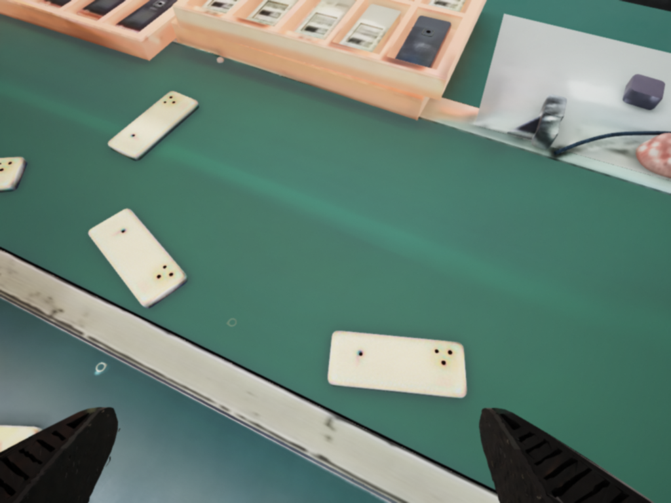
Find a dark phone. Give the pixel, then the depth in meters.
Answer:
(424, 36), 0.539 meters

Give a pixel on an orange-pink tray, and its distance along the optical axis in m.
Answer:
[330,77], 0.547 m

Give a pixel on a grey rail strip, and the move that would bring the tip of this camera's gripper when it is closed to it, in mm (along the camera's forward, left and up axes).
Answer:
(163, 351), offset (249, 149, -58)

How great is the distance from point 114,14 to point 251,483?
67.6cm

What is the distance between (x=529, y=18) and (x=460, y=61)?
185 millimetres

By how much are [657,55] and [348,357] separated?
0.687 m

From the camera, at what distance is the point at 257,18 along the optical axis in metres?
0.564

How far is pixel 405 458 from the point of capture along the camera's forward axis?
32.4 centimetres

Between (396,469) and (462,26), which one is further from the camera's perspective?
(462,26)

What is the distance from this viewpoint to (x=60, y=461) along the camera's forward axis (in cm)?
8.3

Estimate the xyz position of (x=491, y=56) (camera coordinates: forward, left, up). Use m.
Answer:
(0.618, -0.241, 0.301)

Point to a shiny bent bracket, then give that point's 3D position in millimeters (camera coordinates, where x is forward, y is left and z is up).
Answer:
(548,116), at (506, -270, 170)

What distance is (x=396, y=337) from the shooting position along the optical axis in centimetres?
37.1

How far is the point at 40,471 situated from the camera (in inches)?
3.10

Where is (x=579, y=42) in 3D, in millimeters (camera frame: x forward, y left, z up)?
(640, -390, 334)

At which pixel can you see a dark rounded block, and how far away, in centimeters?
[647, 87], 54.7 centimeters

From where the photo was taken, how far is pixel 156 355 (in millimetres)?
366

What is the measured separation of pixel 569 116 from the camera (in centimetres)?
54.6

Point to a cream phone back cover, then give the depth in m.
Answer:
[419, 359], 0.360 m

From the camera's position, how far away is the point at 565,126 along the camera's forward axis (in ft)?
1.756

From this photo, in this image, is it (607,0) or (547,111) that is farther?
(607,0)

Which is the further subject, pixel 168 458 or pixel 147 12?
pixel 147 12

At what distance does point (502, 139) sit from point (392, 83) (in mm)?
161
